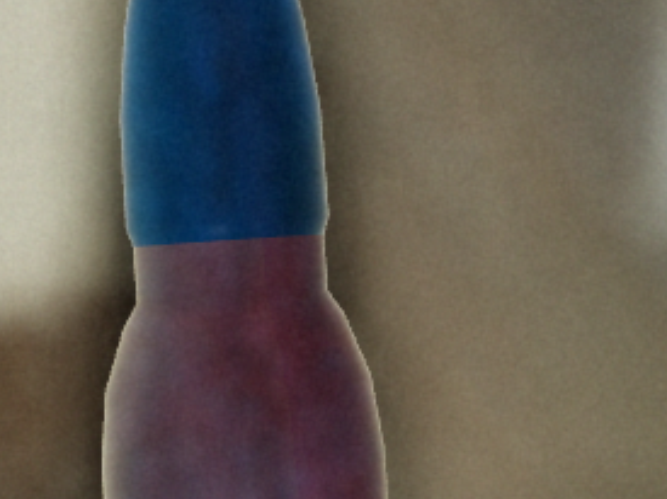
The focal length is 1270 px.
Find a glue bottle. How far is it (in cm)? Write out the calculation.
Location: (217, 432)
Opposite edges: (104, 487), (385, 468)
Size in the image = √((385 - 104)² + (487 - 468)²) = 282 px
Real size ≈ 2.2 cm
Distance = focal length · real size / size in the image = 1270 · 2.2 / 282 = 9.9 cm
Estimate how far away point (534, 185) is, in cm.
12.0
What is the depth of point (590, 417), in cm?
12.0
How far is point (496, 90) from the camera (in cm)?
11.9
